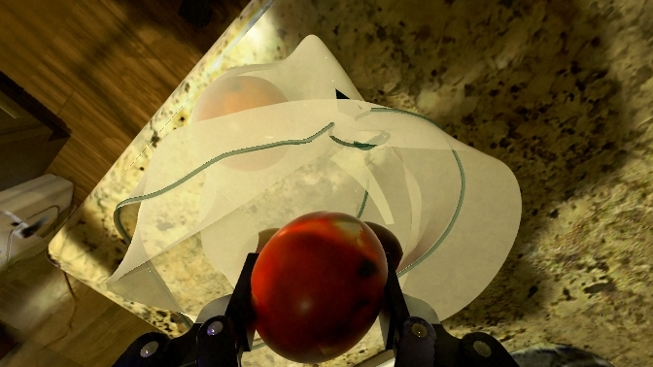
Operator: distance camera the red tomato located at x=337, y=281
[m] Leave out the unit.
Robot: 0.095
Operator: Distance from the spot at pixel x=290, y=50 to the red tomato located at x=337, y=281? [m] Leave out the unit.
Robot: 0.171
Operator: Which is closer to the camera if you compare the spot at pixel x=190, y=8 and the spot at pixel x=354, y=330?
Robot: spot at pixel x=354, y=330
Operator: Tell me which of the spot at pixel x=613, y=350 and the spot at pixel x=290, y=50 sits nearer to the lens.
Robot: spot at pixel x=290, y=50
Operator: Work out how far the spot at pixel x=491, y=100 is from the spot at pixel x=354, y=330. [m] Leave out the unit.
Robot: 0.203
